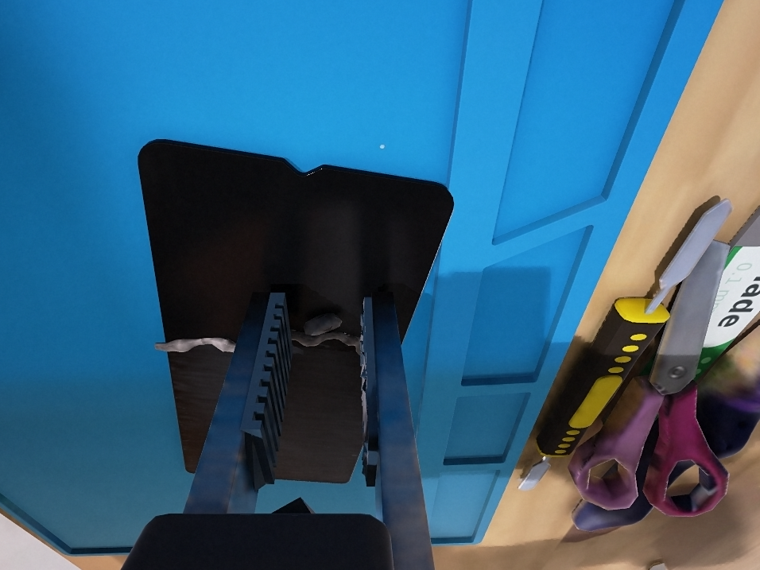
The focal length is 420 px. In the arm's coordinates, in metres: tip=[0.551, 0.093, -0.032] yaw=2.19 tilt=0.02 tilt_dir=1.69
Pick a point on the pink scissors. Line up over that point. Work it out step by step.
Pink scissors: pixel (675, 353)
Spot straight below the gripper: (325, 304)
Error right in the image: about 0.115 m
Error up in the image: about -0.022 m
Image right, in the arm's axes = (cos(yaw), sin(yaw)) = (cos(2.19), sin(2.19)) = (-0.580, 0.814)
Image up, in the arm's axes = (-sin(yaw), cos(yaw)) = (-0.814, -0.580)
Move = error right * image right + error up * image up = 0.115 * (-0.580, 0.814) + (-0.022) * (-0.814, -0.580) = (-0.049, 0.106) m
Target = tip + move = (0.551, 0.093) + (-0.049, 0.106) = (0.502, 0.199) m
Distance to move = sqrt((-0.049)^2 + 0.106^2) = 0.117 m
Lined up already (within 0.02 m)? 0.117 >= 0.02, so no
